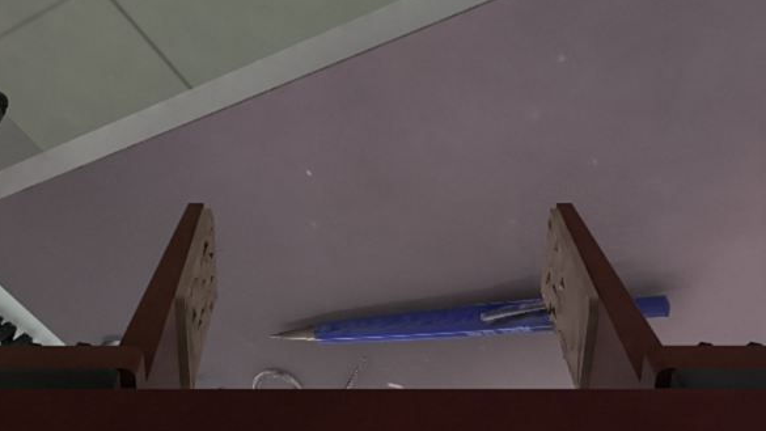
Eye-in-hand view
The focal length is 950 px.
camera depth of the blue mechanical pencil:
301 millimetres
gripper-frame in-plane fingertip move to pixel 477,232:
30 millimetres to the right, 21 millimetres down
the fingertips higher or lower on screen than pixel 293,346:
higher
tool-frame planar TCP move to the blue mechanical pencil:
13 millimetres to the right, 62 millimetres down
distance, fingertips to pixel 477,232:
62 millimetres
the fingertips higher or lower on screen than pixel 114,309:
higher
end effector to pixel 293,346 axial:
96 millimetres
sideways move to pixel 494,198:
33 millimetres to the right
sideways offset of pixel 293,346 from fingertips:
27 millimetres to the left
